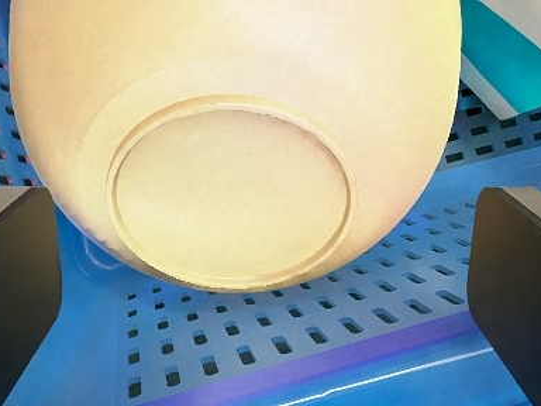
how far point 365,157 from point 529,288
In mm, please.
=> Roughly 50 millimetres
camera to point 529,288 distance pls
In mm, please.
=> Roughly 80 millimetres
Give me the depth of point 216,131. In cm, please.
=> Roughly 11.5 centimetres
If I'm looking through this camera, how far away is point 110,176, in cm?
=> Roughly 12.0 centimetres
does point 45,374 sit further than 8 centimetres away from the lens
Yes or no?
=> Yes
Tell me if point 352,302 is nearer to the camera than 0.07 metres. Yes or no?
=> No
